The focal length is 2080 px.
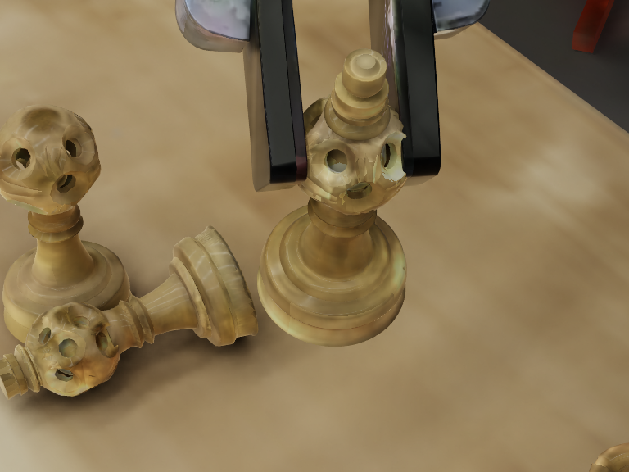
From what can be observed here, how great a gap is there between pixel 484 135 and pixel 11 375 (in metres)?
0.154

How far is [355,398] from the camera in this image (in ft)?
1.568

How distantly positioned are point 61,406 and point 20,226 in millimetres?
69

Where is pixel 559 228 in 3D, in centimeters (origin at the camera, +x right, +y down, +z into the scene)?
(6.2, -0.2, 52.3)

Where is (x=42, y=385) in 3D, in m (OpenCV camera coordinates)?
(-0.062, 0.034, 0.474)

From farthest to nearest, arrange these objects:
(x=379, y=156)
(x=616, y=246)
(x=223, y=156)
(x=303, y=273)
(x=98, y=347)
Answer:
(x=223, y=156) > (x=616, y=246) > (x=98, y=347) > (x=303, y=273) > (x=379, y=156)

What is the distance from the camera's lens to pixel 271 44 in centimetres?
36.2

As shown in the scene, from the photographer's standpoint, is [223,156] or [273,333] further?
[223,156]

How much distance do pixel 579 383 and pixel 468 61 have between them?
133mm

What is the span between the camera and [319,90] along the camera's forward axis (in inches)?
22.55

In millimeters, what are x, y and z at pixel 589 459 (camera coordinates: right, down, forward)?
(61, 49, 461)

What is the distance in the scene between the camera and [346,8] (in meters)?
0.604

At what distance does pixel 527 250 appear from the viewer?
51.7 centimetres

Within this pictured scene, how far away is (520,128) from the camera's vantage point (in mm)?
556

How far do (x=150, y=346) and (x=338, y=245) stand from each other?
120 mm

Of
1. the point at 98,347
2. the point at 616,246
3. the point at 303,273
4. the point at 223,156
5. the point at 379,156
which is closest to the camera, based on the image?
the point at 379,156

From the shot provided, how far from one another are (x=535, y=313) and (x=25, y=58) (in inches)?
6.94

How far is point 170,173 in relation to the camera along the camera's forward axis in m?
0.546

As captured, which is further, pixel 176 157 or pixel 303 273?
pixel 176 157

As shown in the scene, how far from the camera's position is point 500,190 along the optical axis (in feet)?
1.758

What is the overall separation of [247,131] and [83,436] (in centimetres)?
12.0

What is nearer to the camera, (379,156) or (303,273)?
(379,156)

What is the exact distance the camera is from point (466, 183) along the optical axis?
0.538 m
